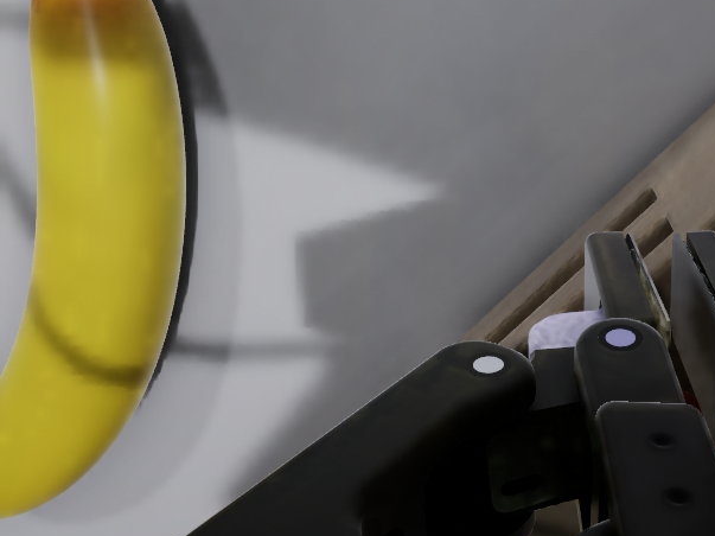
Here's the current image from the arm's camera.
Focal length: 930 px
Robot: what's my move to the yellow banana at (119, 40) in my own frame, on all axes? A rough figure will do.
Head 0.11 m to the left, 0.03 m up and 0.05 m forward.
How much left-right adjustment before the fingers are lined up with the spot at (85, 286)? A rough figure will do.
Close to 0.12 m to the left.
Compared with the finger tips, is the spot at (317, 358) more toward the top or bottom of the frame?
The spot at (317, 358) is closer to the bottom edge than the finger tips.
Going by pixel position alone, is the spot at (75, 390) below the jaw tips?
Yes.
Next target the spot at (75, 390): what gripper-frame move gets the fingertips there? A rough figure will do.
0.13 m to the left, 0.05 m down and 0.04 m forward to get there.
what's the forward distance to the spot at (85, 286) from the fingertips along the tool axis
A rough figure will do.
Close to 0.04 m.
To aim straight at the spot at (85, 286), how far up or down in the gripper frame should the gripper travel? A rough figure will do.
Roughly 0.02 m down.
